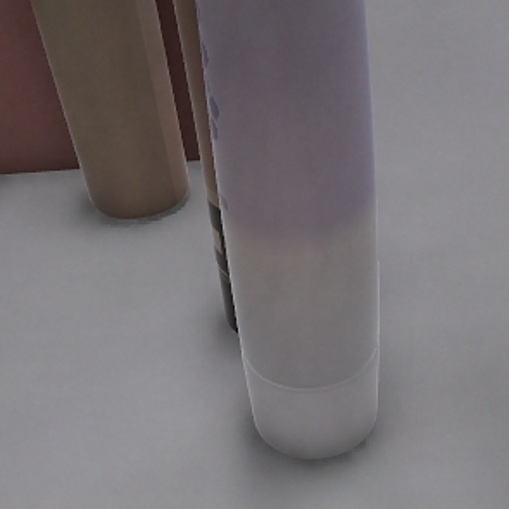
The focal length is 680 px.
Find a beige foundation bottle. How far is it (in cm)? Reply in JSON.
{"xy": [81, 42], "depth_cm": 16.8}
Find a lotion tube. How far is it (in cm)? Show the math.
Location: (280, 233)
Opposite edges: (219, 196), (375, 185)
Size in pixels = √((375 - 219)² + (196 - 185)²) = 156 px
Real size ≈ 2.3 cm
Distance from the camera = focal length × real size / size in pixels = 680 × 2.3 / 156 = 10.0 cm
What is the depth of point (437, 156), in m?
0.22
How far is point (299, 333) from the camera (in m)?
0.11
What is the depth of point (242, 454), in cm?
13.3
